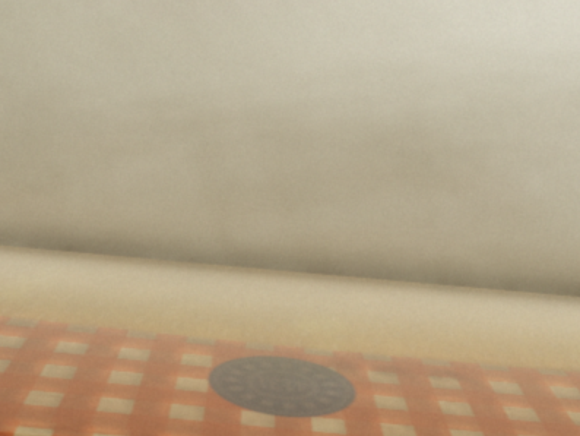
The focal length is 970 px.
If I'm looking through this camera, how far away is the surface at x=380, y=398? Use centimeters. about 15.7 cm
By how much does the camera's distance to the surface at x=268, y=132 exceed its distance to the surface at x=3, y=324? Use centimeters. about 4.9 cm
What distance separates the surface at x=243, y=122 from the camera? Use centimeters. about 21.7 cm
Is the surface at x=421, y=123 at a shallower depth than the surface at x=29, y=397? no
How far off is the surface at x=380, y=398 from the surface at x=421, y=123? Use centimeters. about 8.0 cm
